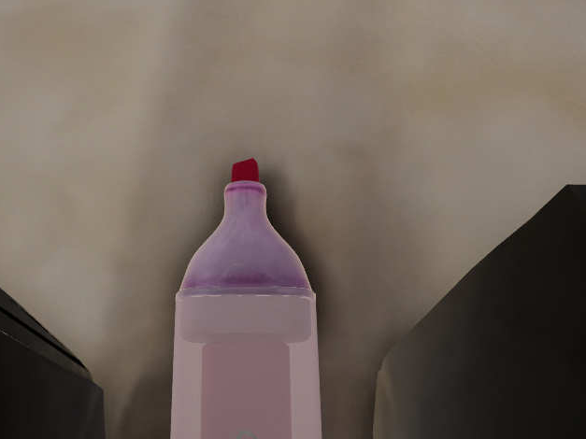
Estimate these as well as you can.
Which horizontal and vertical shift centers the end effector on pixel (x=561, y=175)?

Right by 0.063 m, up by 0.022 m.

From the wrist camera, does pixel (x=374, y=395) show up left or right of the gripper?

Right.

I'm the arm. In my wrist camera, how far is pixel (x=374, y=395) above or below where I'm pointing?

Down by 0.012 m.

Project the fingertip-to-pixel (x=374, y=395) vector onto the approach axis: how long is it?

0.010 m.

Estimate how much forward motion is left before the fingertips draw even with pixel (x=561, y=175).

0.035 m.

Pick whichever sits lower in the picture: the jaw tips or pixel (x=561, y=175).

The jaw tips.

